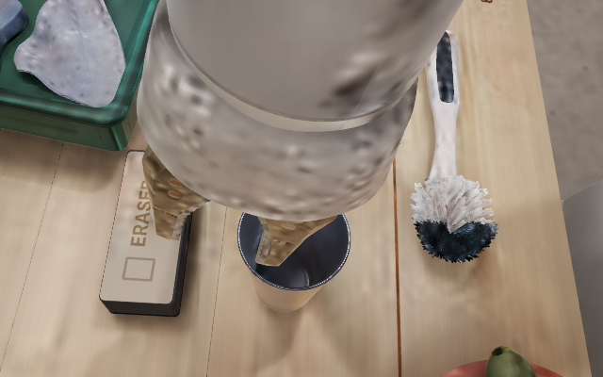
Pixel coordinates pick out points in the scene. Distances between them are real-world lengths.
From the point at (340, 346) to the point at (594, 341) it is 43.2 centimetres.
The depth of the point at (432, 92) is 54.7 centimetres.
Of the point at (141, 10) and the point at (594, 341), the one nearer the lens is the point at (141, 10).
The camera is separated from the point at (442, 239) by 48.1 centimetres.
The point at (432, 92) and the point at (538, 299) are 20.9 centimetres apart.
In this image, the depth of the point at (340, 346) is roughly 44.8 centimetres.
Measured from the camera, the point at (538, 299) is 48.1 centimetres away.
